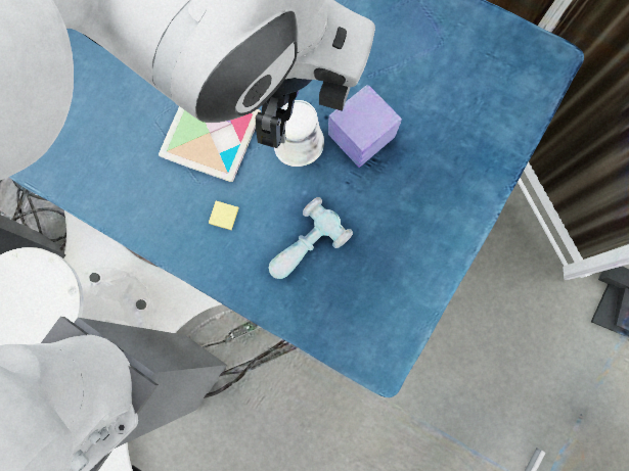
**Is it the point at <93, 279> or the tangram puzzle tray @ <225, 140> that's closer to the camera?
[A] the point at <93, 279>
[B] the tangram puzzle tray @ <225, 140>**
[B] the tangram puzzle tray @ <225, 140>

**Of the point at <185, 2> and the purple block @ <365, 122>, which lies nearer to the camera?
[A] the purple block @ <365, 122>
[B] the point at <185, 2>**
[B] the point at <185, 2>

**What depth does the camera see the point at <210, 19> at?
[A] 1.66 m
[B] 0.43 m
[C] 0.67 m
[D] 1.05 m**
[B] 0.43 m

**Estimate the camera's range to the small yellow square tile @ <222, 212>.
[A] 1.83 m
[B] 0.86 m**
[B] 0.86 m

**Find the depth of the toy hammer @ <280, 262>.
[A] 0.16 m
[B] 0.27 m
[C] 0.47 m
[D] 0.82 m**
[D] 0.82 m

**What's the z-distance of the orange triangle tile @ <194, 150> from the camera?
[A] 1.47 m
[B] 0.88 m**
[B] 0.88 m

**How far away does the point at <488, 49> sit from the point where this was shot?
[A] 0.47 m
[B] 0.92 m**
[B] 0.92 m

